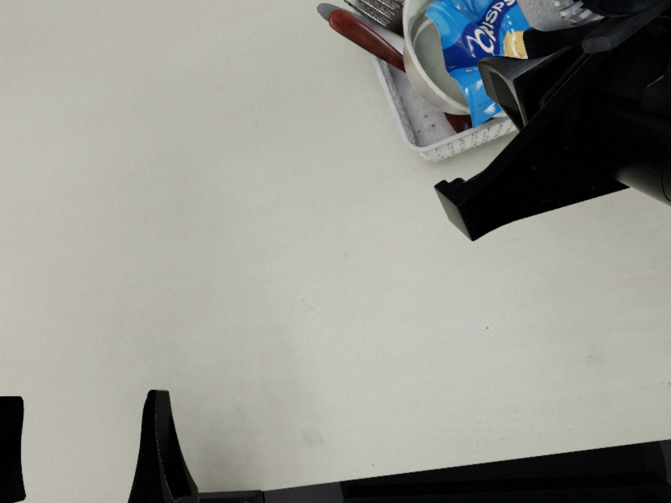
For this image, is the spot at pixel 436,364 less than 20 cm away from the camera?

no

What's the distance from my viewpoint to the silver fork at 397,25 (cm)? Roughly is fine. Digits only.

41

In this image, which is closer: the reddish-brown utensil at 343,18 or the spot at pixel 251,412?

reddish-brown utensil at 343,18

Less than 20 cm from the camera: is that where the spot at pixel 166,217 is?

no

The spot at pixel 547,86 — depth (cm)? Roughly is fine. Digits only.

20

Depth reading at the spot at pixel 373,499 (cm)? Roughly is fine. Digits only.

98

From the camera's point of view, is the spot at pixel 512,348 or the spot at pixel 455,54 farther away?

spot at pixel 512,348

